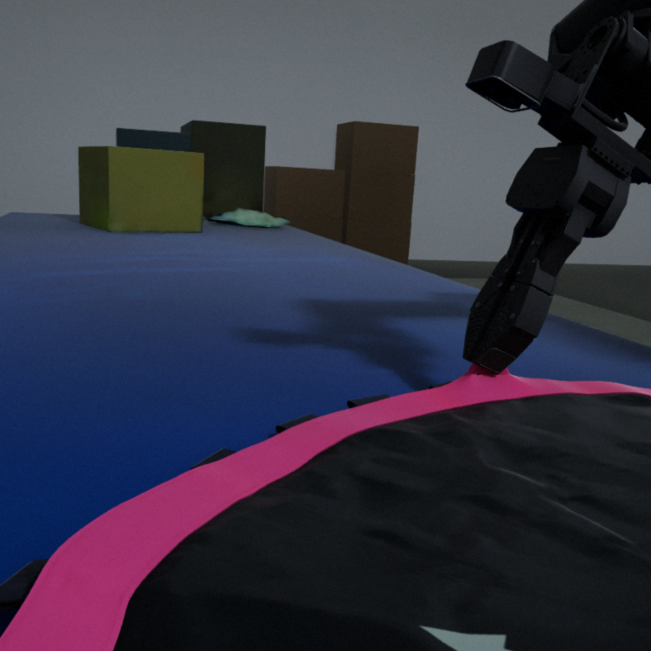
From where the picture was taken, the carton at (111, 206) is about 1.983 m away.
The distance from the carton at (111, 206) to the pale rag at (259, 216) is 0.602 m.
The z-distance from the camera to the pale rag at (259, 216) is 2.449 m.
Comparing pixel (194, 581) and pixel (243, 487), the smaller distance from the camera belongs to pixel (194, 581).
distance from pixel (50, 617) to pixel (492, 463) is roughly 0.300 m
Weighing pixel (618, 420) against pixel (50, 617) for camera distance, the nearer is pixel (50, 617).
Relative to the camera, pixel (211, 355) sits at a depth of 0.717 m.
